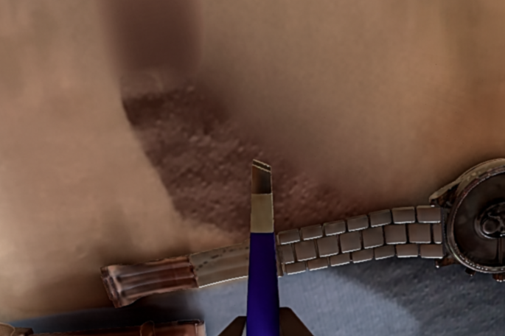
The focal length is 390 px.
Q1. How far forward must the end effector still travel before its fingertips come level with the dark wristwatch @ [489, 217]? Answer in mm. Just the number.
A1. 39

Q2. how much left or right till im lined up with the dark wristwatch @ [489, 217]
Answer in mm.
A2. 83 to the right

Q3. What's the image-vertical offset of the dark wristwatch @ [489, 217] from the gripper's line in the wrist camera? Answer in mm.
A3. 20 up

